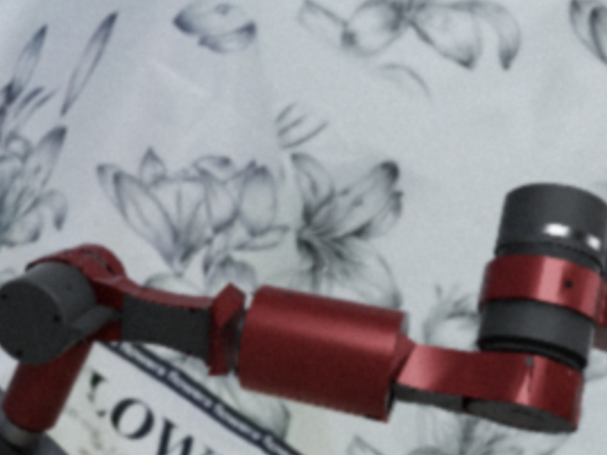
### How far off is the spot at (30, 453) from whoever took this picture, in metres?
0.81

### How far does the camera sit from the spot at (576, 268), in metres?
0.68

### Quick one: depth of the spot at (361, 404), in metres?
0.68

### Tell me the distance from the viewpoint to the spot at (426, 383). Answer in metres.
0.68

